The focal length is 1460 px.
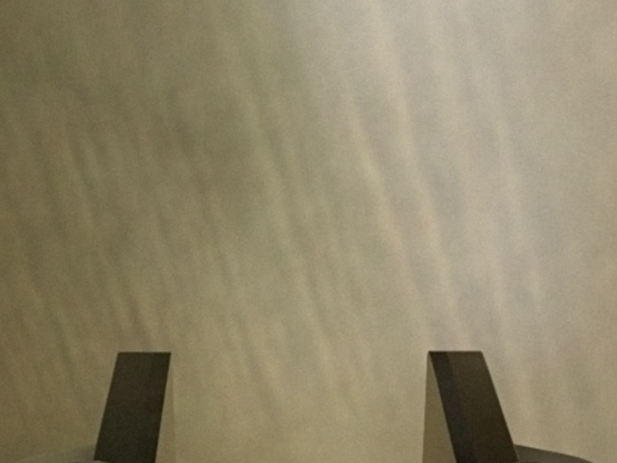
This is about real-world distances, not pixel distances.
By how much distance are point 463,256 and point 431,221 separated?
11mm

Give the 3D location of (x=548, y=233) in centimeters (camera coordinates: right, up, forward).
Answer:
(4.8, 0.0, 29.3)

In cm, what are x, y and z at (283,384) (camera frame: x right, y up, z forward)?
(-0.5, -3.1, 29.7)

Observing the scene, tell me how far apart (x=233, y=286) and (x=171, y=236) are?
0.66 inches

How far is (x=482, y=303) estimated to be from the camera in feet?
0.974

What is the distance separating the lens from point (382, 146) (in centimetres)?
27.8

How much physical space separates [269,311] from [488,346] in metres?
0.047

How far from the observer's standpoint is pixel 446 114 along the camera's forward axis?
0.277m

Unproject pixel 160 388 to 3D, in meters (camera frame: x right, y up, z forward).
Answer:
(-0.019, -0.020, 0.189)

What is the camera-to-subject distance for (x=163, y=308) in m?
0.285

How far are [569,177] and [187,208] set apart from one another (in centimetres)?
7.5

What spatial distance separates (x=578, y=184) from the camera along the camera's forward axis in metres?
0.289

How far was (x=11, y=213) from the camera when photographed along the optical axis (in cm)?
27.1

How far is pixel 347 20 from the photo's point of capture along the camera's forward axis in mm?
266

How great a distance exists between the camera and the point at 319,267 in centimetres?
28.7

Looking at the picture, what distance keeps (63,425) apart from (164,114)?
7.0 cm

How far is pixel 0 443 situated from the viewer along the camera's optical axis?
0.292 metres
